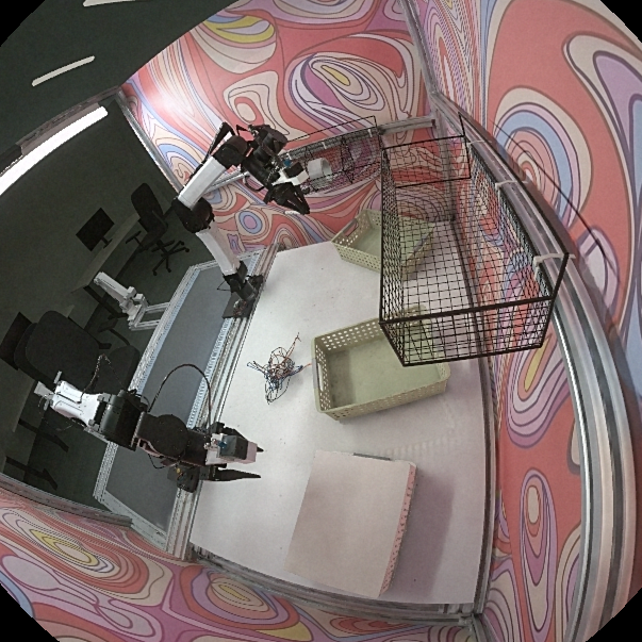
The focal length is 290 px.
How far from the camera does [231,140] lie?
58.0 cm

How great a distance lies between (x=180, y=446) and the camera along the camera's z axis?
32.5 cm

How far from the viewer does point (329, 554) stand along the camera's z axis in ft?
1.34

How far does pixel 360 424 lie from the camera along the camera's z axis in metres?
0.63

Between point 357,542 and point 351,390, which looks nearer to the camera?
point 357,542

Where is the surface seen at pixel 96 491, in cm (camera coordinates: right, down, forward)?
(-90.2, 69.0, 77.0)

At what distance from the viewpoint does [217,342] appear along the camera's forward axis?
98.8 cm

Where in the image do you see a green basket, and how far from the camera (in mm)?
[365,367], 715 mm

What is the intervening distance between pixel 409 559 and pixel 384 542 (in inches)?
4.13

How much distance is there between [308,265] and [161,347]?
2.366ft

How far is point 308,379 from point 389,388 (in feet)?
0.72

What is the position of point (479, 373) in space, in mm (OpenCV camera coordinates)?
(372, 124, 602)

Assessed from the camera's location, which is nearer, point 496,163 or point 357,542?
point 496,163

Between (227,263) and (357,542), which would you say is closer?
(357,542)

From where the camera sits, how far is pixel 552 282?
0.18 metres

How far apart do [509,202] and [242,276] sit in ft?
2.77

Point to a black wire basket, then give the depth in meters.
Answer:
[496,306], 0.191 meters

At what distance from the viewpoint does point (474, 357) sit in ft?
0.84

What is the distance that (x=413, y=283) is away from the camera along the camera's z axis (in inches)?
32.21
